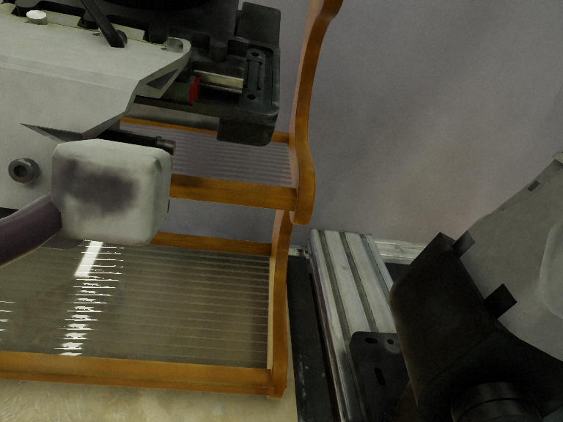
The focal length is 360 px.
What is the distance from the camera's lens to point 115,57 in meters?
0.09

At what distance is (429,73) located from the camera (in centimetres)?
41.1

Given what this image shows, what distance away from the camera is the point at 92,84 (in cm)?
7.9

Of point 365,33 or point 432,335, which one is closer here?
point 432,335

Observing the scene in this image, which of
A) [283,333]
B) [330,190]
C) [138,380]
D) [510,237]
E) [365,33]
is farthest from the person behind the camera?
[330,190]

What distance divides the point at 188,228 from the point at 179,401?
0.26 metres

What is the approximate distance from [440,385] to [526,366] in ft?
0.12

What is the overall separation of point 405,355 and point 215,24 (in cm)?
17.6

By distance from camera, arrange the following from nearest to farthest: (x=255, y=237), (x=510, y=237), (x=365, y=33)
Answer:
(x=510, y=237) → (x=365, y=33) → (x=255, y=237)

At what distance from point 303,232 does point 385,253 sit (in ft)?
0.38

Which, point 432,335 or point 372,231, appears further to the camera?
point 372,231

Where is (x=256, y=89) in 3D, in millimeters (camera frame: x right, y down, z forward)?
(-10, -47, 140)

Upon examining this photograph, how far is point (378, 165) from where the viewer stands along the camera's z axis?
465 millimetres

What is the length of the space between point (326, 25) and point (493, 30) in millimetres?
247

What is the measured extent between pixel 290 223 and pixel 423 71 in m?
0.24

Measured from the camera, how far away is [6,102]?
0.254 feet

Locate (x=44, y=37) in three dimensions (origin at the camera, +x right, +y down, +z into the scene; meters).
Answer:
(-0.063, -0.046, 0.096)

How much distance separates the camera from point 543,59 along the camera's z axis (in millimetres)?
409

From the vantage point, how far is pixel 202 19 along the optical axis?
12.8 cm

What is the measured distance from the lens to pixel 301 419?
0.29 meters

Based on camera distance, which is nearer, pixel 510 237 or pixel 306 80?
pixel 510 237

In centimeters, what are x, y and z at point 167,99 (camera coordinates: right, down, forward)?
(-4.1, -4.0, 12.8)

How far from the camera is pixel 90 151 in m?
0.06
